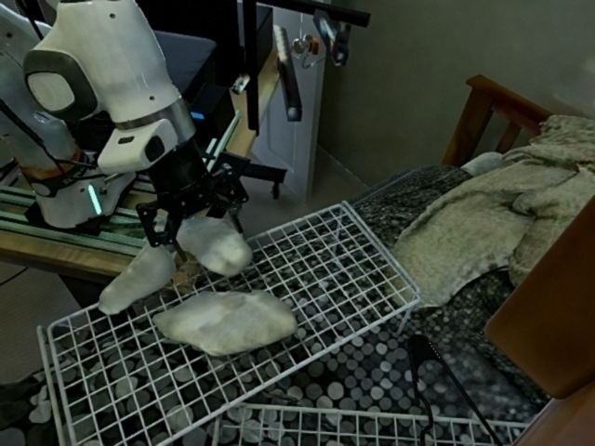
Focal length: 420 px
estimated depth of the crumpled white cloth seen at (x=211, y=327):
60.3 centimeters
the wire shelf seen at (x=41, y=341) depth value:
59.8 centimeters
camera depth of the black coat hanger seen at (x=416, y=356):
64.7 centimeters
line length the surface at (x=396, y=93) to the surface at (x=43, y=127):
133.1 centimeters
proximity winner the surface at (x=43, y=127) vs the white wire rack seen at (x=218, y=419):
The white wire rack seen at (x=218, y=419)
